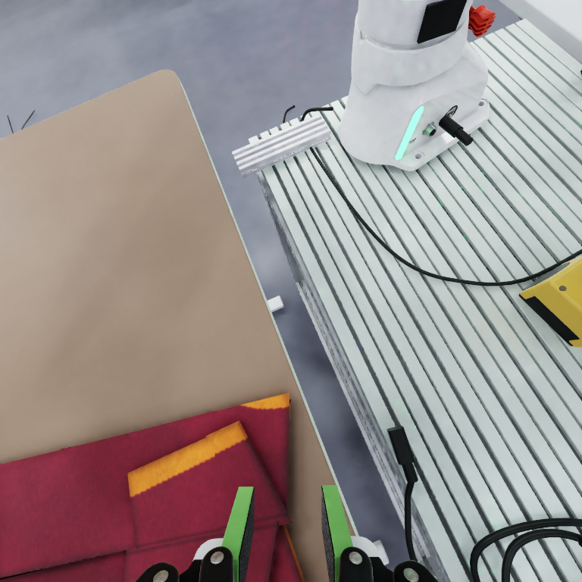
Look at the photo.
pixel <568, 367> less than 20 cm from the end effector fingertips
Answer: No
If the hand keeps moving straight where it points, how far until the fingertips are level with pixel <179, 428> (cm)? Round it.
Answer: Approx. 7 cm
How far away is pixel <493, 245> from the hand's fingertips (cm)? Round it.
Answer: Approx. 39 cm
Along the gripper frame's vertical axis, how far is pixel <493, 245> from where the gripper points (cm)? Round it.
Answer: Up by 20 cm
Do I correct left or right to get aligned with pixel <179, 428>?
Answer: Left
